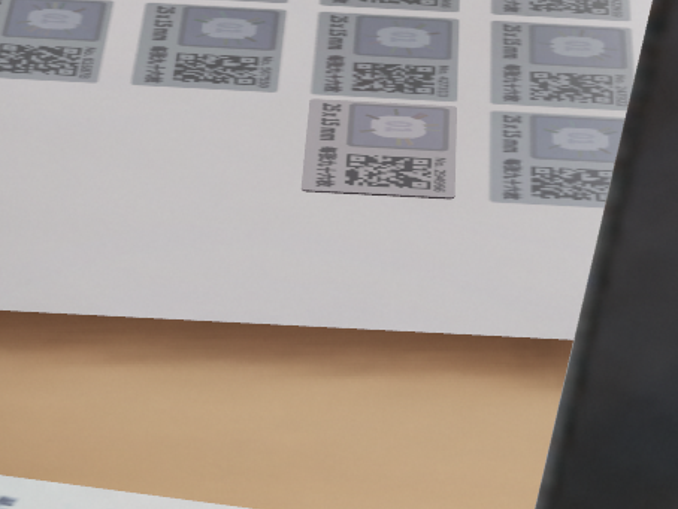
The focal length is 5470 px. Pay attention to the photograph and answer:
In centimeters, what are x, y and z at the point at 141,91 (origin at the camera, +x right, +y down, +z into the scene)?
(-2.0, -1.6, 54.9)

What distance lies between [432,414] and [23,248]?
4.6cm

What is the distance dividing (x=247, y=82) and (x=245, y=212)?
36 mm

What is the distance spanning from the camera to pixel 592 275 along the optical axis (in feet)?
0.842

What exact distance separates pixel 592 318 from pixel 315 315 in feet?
0.789

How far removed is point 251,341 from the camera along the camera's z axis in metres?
0.502

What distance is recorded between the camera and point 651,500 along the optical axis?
26.0 centimetres

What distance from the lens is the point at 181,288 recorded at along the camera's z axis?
502 millimetres

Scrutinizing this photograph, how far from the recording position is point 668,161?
253mm

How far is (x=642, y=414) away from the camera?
258mm

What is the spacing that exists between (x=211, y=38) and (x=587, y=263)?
0.224 ft

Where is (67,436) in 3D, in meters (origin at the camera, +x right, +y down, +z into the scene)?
(-0.024, 0.016, 0.480)

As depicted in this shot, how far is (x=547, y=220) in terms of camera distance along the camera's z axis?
0.522 meters

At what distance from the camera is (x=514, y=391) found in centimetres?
49.3

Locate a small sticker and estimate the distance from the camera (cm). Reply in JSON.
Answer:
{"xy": [362, 130], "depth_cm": 54.1}
